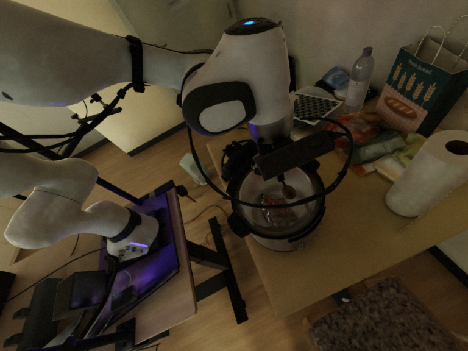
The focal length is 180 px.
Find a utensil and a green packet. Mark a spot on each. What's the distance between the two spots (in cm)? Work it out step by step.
Utensil: pixel (287, 191), depth ≈ 47.0 cm
Green packet: pixel (360, 153), depth ≈ 71.3 cm
Difference across the image ≈ 39.3 cm
Depth difference = 71.3 - 47.0 = 24.3 cm
Distance = sqrt(difference across the image^2 + depth difference^2) = sqrt(39.3^2 + 24.3^2) = 46.2 cm
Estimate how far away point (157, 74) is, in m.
0.31
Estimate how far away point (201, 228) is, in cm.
162.5
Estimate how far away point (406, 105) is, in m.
0.66
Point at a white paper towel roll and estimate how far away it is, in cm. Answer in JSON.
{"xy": [432, 181], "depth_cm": 42.0}
